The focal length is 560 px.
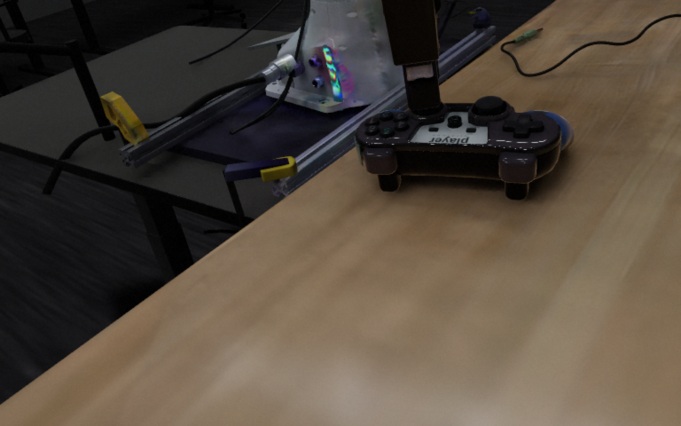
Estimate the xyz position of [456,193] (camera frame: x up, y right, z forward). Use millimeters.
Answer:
(14, 81, 395)

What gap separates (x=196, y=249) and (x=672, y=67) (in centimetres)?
182.3

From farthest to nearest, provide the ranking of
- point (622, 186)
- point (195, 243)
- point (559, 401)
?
1. point (195, 243)
2. point (622, 186)
3. point (559, 401)

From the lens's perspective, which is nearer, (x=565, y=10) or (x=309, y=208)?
(x=309, y=208)

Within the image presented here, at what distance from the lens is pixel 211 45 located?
126.1 cm

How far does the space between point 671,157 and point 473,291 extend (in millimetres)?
195

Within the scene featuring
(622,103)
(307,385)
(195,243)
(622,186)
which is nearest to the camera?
(307,385)

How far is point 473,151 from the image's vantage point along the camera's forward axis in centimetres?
36.7

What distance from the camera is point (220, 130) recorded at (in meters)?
0.82

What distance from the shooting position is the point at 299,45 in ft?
2.63

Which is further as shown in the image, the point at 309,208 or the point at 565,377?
the point at 309,208

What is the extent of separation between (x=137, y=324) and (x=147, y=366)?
0.04m

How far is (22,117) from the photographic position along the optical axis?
103.1 centimetres

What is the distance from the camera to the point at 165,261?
145.4cm

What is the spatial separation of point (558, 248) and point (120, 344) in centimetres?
25.6

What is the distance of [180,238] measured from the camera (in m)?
1.46

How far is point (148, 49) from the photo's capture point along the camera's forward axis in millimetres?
1308

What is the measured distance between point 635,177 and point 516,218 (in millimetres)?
91

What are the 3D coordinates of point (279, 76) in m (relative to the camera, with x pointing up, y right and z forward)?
(0.192, -0.086, 0.797)

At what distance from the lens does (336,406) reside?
0.849ft

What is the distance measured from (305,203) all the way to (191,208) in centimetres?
32.7

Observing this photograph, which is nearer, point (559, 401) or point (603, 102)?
point (559, 401)

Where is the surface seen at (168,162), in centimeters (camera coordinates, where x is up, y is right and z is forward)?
(7.0, -24.0, 79.0)
